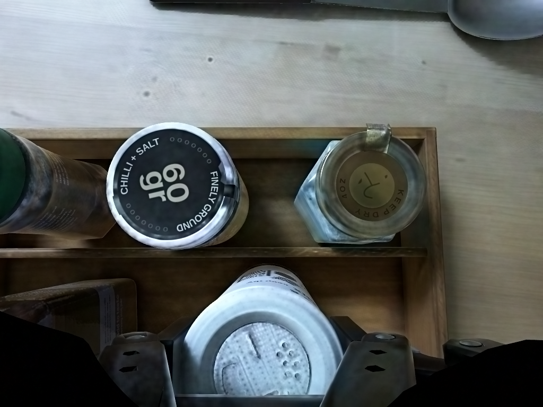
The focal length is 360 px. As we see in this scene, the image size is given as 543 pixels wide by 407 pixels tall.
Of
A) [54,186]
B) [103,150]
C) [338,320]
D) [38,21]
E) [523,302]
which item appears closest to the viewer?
[338,320]

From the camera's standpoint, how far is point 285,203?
0.765 feet

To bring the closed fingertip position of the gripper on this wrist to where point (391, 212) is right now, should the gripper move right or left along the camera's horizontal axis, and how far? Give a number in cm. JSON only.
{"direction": "right", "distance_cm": 5.5}

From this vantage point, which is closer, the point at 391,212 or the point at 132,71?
the point at 391,212

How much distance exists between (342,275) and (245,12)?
0.197 metres

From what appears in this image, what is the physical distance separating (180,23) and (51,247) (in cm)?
17.7

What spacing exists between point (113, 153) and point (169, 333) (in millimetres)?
150

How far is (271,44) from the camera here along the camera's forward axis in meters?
0.255

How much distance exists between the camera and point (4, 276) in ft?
0.740

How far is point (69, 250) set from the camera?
0.191 metres

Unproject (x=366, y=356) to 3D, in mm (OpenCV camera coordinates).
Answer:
(16, 26, 60)

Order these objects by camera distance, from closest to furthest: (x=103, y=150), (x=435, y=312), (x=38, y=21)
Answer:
(x=435, y=312) < (x=103, y=150) < (x=38, y=21)

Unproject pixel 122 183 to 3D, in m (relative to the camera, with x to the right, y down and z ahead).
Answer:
(-0.062, -0.008, 0.147)

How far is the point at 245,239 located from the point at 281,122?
3.34 inches

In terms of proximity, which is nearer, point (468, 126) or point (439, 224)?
point (439, 224)

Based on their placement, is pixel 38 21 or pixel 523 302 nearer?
pixel 523 302

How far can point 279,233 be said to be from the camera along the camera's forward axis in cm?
23.1

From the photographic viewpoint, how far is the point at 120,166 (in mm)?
148

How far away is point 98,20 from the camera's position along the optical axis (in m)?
0.256

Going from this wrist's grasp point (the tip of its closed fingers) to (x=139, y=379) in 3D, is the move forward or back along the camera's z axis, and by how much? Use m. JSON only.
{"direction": "back", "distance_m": 0.086}

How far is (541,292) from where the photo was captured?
23.6 cm

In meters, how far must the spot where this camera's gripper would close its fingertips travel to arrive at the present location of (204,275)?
0.100

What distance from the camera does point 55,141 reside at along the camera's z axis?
0.196 meters

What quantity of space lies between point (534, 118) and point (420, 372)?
245mm

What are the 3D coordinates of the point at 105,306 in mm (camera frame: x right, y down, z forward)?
(-84, 52, 181)

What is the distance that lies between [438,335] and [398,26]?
209 mm

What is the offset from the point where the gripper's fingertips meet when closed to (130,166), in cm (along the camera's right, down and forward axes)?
(-5.6, -6.8, 1.2)
